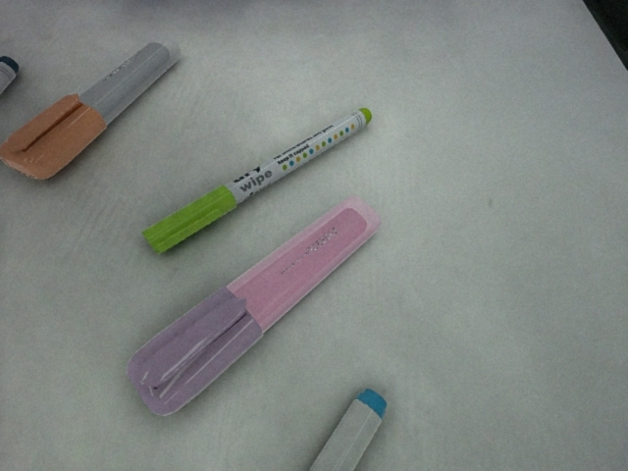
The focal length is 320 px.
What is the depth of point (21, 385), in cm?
11.9
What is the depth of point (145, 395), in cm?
10.7
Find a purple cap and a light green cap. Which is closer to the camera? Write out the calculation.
Purple cap: at (158, 381), depth: about 10.6 cm
Light green cap: at (198, 212), depth: about 14.8 cm
Depths: 10.6 < 14.8
Closer: purple cap
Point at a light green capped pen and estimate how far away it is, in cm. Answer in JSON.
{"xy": [277, 167], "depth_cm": 16.8}
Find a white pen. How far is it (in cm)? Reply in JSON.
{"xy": [350, 435], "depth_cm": 11.1}
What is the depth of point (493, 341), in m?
0.144
